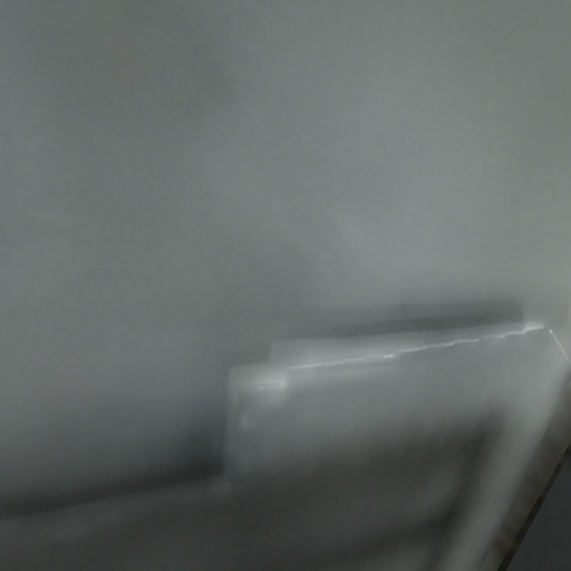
> what depth is the spot at pixel x=521, y=535 at
70cm
> From where this photo was taken, how far away is the spot at pixel x=526, y=524?
69cm
> In this picture, how far from the camera is the spot at pixel x=516, y=540?
71cm
